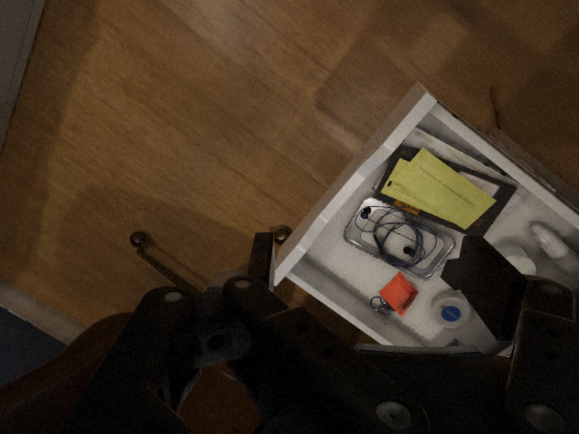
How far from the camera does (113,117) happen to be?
1.290 meters

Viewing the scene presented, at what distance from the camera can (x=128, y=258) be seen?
1.516 m

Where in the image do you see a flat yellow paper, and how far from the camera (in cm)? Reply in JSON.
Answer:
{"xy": [420, 172], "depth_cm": 55.0}

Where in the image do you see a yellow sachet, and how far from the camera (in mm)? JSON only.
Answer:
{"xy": [389, 189], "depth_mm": 575}

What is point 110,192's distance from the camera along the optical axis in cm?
141.0

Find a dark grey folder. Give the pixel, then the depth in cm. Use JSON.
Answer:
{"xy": [403, 152], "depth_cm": 55.4}

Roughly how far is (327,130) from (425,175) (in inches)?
26.21

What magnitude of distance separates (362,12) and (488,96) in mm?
392

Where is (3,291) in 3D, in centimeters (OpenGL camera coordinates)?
(-115.1, -30.0, -164.5)

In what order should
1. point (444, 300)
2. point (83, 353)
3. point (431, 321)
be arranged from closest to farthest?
point (444, 300) < point (431, 321) < point (83, 353)

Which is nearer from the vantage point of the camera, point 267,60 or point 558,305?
point 558,305

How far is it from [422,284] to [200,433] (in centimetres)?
75.7

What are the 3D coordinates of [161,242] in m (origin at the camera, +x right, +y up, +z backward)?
(-0.456, -0.092, -1.459)

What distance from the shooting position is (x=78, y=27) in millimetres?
1193

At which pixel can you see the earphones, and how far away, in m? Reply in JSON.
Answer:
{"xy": [412, 251], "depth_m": 0.613}

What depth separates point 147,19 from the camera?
1147mm

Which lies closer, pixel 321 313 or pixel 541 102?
pixel 541 102

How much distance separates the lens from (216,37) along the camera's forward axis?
1132 millimetres

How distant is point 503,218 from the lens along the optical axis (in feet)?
1.903

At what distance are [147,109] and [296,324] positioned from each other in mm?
1297

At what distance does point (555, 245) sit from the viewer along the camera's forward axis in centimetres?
55.3
